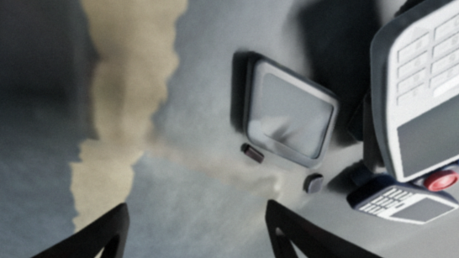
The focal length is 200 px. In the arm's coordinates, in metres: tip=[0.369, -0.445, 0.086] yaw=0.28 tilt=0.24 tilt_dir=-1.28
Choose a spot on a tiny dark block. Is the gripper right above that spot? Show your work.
Tiny dark block: pixel (247, 150)
Going straight down, the gripper lands at: (195, 123)
Offset right in the picture: about 0.050 m
Offset up in the picture: about -0.026 m
Picture right, in the arm's axes = (cos(yaw), sin(yaw)) = (cos(0.28), sin(0.28)) = (0.961, 0.276)
Picture up, in the arm's axes = (-sin(yaw), cos(yaw)) = (-0.276, 0.961)
Move = offset right * picture right + offset up * picture up = 0.050 * (0.961, 0.276) + (-0.026) * (-0.276, 0.961) = (0.055, -0.011) m
Goal = tip + move = (0.369, -0.445) + (0.055, -0.011) = (0.424, -0.456) m
Distance to move = sqrt(0.055^2 + (-0.011)^2) = 0.056 m
Lined up (within 0.02 m)? 0.056 >= 0.02, so no
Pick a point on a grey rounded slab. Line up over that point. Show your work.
Grey rounded slab: pixel (276, 103)
Going straight down, the gripper lands at: (195, 123)
Offset right in the picture: about 0.061 m
Offset up in the picture: about 0.028 m
Picture right, in the arm's axes = (cos(yaw), sin(yaw)) = (cos(0.28), sin(0.28)) = (0.961, 0.276)
Picture up, in the arm's axes = (-sin(yaw), cos(yaw)) = (-0.276, 0.961)
Move = offset right * picture right + offset up * picture up = 0.061 * (0.961, 0.276) + 0.028 * (-0.276, 0.961) = (0.051, 0.044) m
Goal = tip + move = (0.369, -0.445) + (0.051, 0.044) = (0.420, -0.401) m
Distance to move = sqrt(0.051^2 + 0.044^2) = 0.067 m
Lined up to begin with (within 0.02 m)? 0.067 >= 0.02, so no
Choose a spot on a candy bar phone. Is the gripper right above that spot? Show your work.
Candy bar phone: pixel (394, 196)
Going straight down, the gripper lands at: (195, 123)
Offset right in the picture: about 0.204 m
Offset up in the picture: about -0.072 m
Picture right, in the arm's axes = (cos(yaw), sin(yaw)) = (cos(0.28), sin(0.28)) = (0.961, 0.276)
Picture up, in the arm's axes = (-sin(yaw), cos(yaw)) = (-0.276, 0.961)
Move = offset right * picture right + offset up * picture up = 0.204 * (0.961, 0.276) + (-0.072) * (-0.276, 0.961) = (0.216, -0.013) m
Goal = tip + move = (0.369, -0.445) + (0.216, -0.013) = (0.585, -0.458) m
Distance to move = sqrt(0.216^2 + (-0.013)^2) = 0.216 m
Lined up (within 0.02 m)? 0.216 >= 0.02, so no
